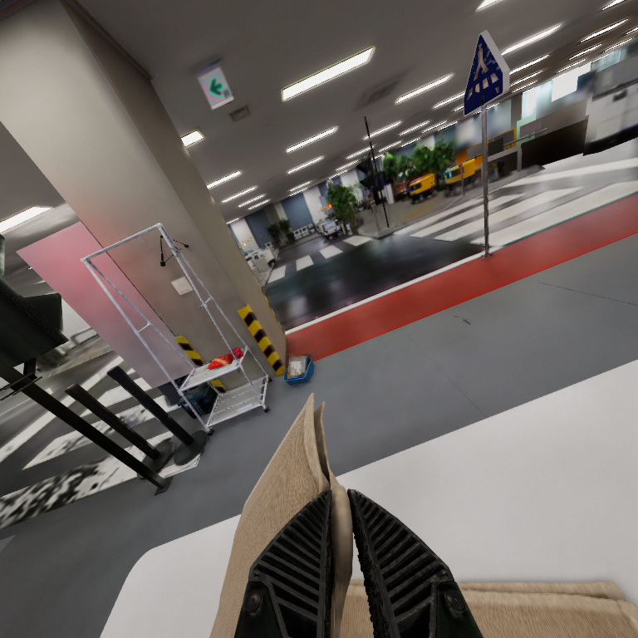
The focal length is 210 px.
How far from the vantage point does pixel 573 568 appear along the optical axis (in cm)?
25.8

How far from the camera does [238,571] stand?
183 millimetres

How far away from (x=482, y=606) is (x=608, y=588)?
0.441ft

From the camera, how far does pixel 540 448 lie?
1.186 ft

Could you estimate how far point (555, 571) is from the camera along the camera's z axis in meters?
0.261

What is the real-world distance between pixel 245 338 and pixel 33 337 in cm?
118.5

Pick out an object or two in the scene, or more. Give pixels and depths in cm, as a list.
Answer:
- rack [252,402]: 186.4 cm
- post [119,375]: 145.6 cm

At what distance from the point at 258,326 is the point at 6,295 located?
4.480ft

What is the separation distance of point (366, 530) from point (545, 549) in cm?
38.9

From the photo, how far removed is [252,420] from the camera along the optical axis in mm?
1795

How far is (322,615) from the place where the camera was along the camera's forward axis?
0.065 metres

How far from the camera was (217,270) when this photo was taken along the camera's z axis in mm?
1701

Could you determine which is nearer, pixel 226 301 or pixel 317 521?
pixel 317 521

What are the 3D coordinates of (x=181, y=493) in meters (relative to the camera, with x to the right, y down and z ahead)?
(-0.937, 1.192, 1.460)

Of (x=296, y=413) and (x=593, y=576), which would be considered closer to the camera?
(x=593, y=576)

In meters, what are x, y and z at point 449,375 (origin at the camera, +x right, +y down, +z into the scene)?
(0.890, 0.384, 1.467)

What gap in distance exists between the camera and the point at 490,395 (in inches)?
49.11

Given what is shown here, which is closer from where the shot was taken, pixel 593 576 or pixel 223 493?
pixel 593 576
